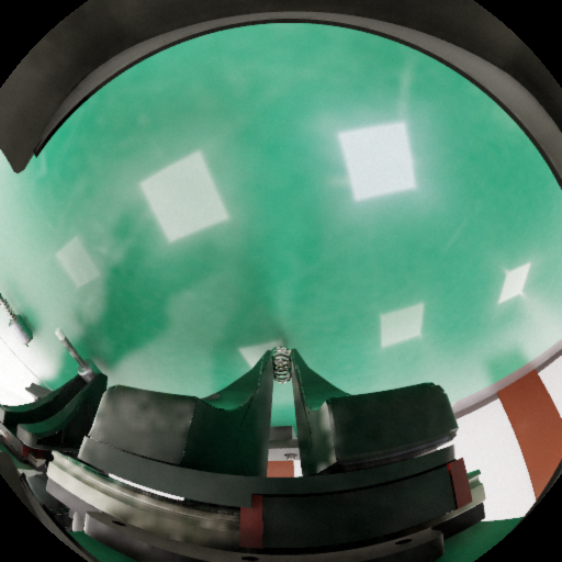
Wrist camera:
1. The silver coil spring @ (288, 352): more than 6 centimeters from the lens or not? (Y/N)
Y
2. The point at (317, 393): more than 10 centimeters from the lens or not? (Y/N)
N
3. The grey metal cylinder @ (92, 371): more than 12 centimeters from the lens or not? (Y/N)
Y
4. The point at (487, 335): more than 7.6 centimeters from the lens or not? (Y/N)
Y
